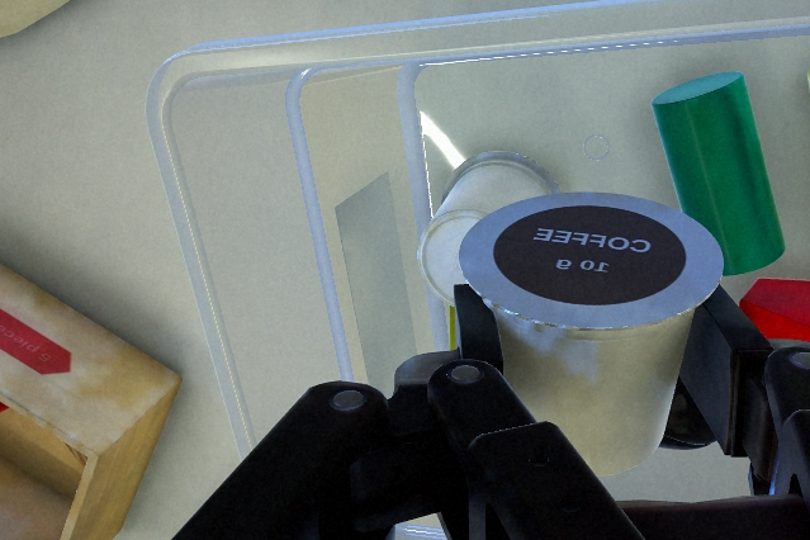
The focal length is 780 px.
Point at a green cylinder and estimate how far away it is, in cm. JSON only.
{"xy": [709, 109], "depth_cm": 23.2}
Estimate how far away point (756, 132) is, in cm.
24.1
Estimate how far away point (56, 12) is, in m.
0.321
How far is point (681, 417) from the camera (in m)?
0.250
